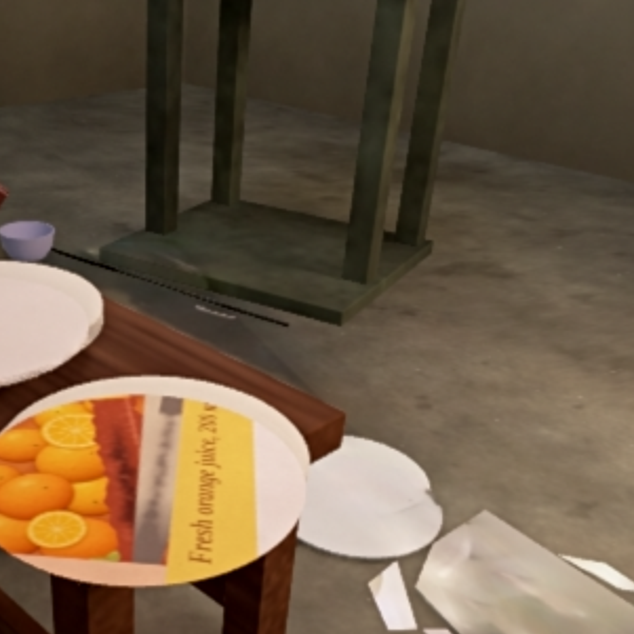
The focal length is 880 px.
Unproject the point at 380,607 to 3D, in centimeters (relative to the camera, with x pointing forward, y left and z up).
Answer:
(88.5, -6.4, -29.7)

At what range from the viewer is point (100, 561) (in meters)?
0.44

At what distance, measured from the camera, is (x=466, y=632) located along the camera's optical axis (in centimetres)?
86.3

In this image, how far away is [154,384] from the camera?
0.64 metres

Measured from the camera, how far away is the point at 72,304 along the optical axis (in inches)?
27.89

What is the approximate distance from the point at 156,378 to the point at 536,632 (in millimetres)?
485

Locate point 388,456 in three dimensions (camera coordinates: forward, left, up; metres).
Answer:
(1.155, -0.091, -0.183)

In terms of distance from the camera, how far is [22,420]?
0.57 metres

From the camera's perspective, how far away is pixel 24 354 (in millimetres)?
618

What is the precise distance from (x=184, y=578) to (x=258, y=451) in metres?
0.13

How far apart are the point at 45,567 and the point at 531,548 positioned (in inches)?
27.42

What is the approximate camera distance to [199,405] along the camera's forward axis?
23.93 inches

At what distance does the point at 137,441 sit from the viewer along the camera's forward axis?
55.6 centimetres

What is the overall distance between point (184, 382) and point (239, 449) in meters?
0.11

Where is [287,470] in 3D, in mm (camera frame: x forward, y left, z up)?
(544, 19, -96)

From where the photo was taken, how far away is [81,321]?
0.68 m
